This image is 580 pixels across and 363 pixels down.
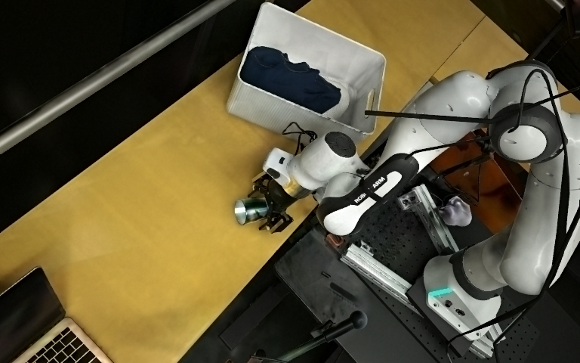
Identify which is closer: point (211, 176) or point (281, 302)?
point (211, 176)

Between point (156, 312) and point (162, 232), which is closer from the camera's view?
point (156, 312)

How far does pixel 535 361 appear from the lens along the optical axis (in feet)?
4.721

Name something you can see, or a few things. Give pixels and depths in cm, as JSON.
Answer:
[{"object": "white bag", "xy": [458, 212], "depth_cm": 149.5}]

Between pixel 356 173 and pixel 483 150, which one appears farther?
pixel 483 150

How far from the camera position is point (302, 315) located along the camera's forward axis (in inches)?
81.17

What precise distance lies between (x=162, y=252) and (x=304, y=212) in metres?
0.383

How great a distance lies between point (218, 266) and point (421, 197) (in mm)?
598

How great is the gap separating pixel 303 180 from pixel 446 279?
1.457 ft

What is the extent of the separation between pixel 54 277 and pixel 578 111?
1.870 m

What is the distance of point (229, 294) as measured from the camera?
1.223 metres

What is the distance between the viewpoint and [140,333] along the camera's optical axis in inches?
44.12

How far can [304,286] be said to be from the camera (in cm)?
128.4

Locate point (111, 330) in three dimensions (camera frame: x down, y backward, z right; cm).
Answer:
(31.3, -110.3, -37.5)

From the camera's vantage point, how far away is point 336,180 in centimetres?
111.2

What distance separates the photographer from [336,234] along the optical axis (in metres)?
1.087

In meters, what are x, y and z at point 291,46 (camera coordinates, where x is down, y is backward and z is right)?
(-0.395, -1.538, 0.006)

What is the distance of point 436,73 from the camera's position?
5.867 ft
